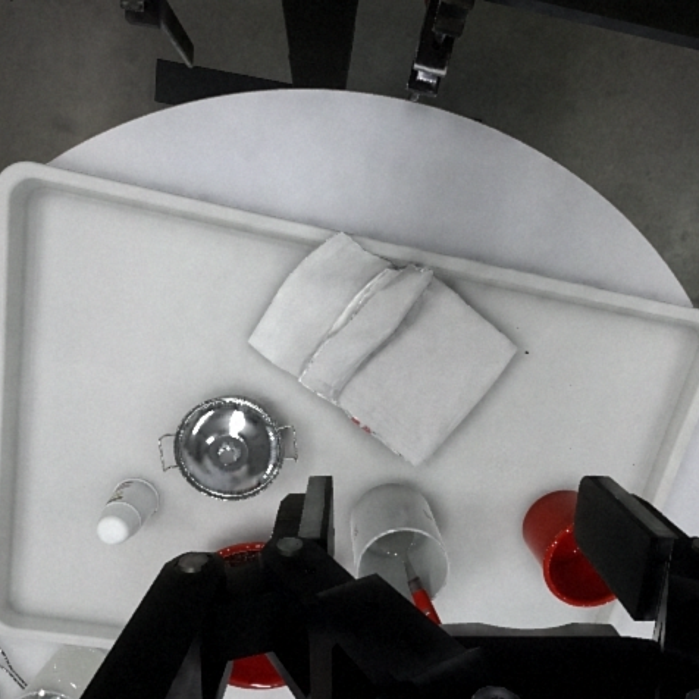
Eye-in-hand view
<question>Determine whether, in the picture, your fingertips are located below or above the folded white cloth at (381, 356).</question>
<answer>below</answer>
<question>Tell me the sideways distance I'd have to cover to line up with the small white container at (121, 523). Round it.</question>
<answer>23 cm left</answer>
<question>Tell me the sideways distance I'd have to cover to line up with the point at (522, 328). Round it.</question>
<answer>14 cm right</answer>
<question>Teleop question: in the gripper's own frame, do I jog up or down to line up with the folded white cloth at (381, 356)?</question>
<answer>down</answer>
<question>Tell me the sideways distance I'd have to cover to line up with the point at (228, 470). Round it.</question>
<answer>14 cm left</answer>
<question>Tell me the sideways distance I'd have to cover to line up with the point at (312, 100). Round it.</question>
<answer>6 cm left</answer>
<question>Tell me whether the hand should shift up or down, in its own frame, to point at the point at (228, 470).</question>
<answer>down</answer>
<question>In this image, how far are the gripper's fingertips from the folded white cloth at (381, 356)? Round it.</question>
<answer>35 cm</answer>
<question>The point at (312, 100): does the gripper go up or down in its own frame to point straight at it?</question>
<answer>up</answer>
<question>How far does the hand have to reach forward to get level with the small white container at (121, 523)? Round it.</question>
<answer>29 cm</answer>
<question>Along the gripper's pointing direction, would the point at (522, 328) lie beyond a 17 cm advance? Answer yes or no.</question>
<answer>yes</answer>
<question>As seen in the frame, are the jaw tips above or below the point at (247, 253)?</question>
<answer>below</answer>
